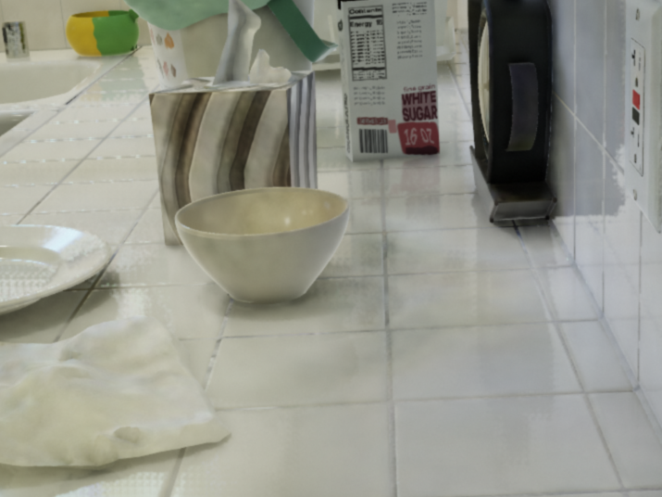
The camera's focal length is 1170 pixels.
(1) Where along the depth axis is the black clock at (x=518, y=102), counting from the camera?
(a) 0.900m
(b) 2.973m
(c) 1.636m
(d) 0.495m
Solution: (a)
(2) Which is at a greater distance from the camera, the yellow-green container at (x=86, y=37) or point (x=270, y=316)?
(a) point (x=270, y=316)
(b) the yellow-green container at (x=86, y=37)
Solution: (b)
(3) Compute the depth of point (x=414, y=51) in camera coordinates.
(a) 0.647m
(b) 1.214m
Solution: (b)
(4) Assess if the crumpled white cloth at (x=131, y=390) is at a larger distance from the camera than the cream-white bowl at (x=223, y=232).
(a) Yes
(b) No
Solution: (b)
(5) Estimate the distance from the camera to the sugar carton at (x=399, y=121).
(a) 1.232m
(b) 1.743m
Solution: (a)
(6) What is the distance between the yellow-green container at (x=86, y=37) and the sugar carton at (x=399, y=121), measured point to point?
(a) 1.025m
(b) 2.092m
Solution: (a)
